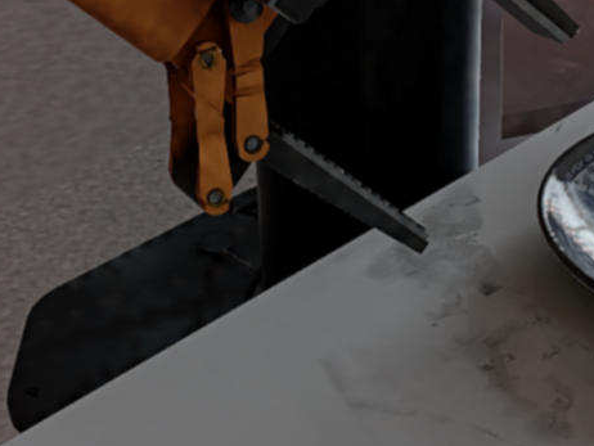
[request] Figure out whether pixel (179, 37) or pixel (44, 369) is nearer the camera.
[reply] pixel (179, 37)
[request] Is pixel (545, 149) or pixel (584, 396) the nearer one?
[reply] pixel (584, 396)
[request] Depth of pixel (440, 208) from the viewer (inches)?
[reply] 29.7
[request] Where along the depth axis is pixel (495, 199), counting from the camera (inches)?
[reply] 29.9
[request] From this vantage point, how far off is pixel (530, 243) (inches)?
[reply] 28.6
[request] Tell me the distance between pixel (44, 369) and pixel (179, 37). Measure in inches.
[reply] 32.3
